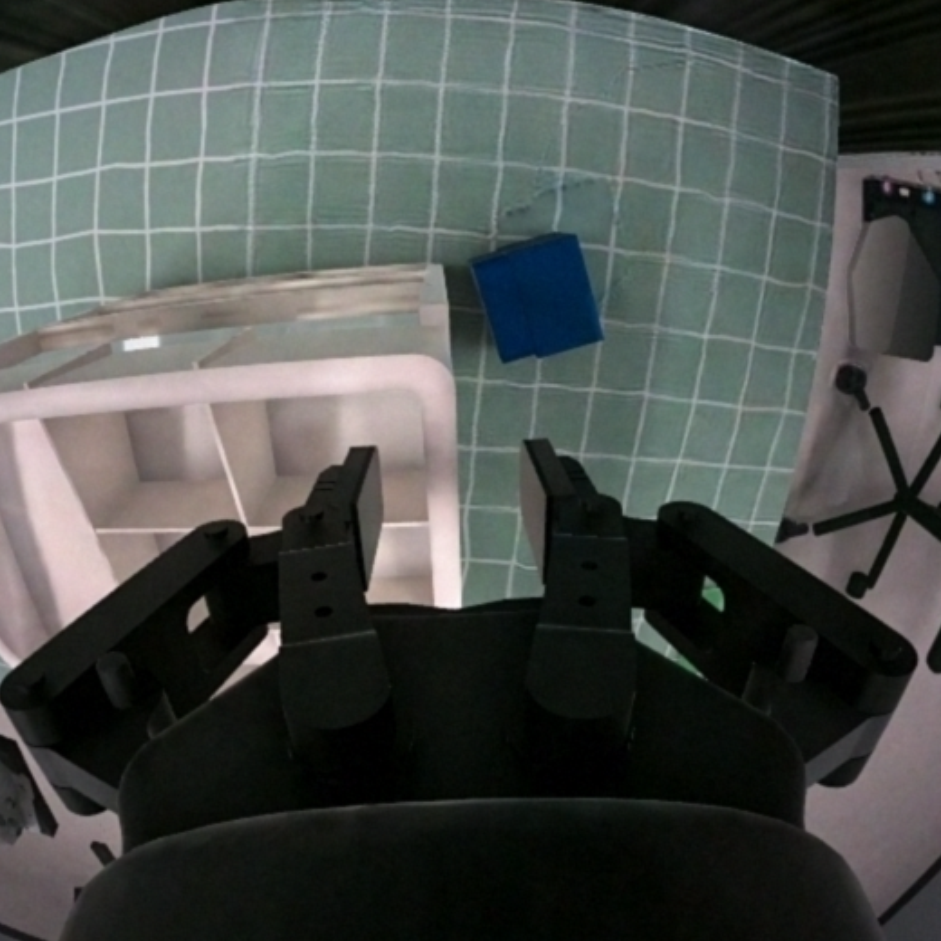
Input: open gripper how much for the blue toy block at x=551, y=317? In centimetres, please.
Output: 6.1 cm
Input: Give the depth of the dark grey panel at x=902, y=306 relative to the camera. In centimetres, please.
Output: 103.2 cm
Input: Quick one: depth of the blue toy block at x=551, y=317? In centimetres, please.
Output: 31.9 cm
